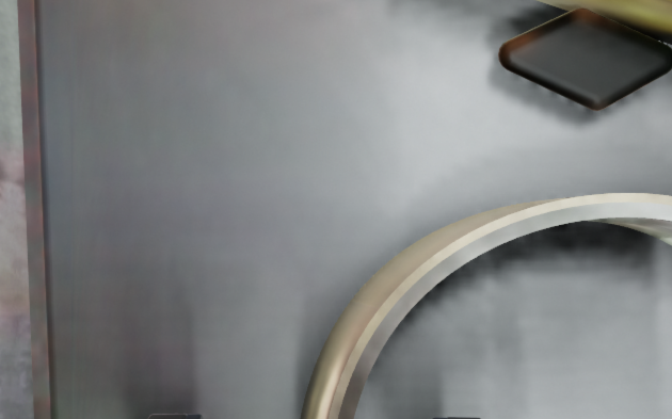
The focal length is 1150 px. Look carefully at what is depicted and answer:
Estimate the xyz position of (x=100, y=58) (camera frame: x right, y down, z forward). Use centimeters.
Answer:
(-3.6, -2.3, 17.7)

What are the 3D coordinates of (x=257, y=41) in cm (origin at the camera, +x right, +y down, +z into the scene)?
(-1.2, -2.6, 17.8)

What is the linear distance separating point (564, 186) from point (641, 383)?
3.3cm

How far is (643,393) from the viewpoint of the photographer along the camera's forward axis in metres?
0.176

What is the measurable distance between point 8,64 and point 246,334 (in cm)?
90.3

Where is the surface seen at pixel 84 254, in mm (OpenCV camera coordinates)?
(-39, 7, 176)

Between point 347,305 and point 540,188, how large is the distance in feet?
0.114

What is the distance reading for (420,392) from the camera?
0.176m

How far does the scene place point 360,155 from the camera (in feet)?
0.581

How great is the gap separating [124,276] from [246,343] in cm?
2.2

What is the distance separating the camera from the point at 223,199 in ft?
0.580

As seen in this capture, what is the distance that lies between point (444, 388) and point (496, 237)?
33mm

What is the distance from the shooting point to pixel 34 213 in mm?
185

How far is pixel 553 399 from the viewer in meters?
0.176

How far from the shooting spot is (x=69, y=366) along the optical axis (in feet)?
0.576

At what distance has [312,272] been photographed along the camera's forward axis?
176mm

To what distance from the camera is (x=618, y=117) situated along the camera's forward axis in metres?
0.178

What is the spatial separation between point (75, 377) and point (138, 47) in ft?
0.170
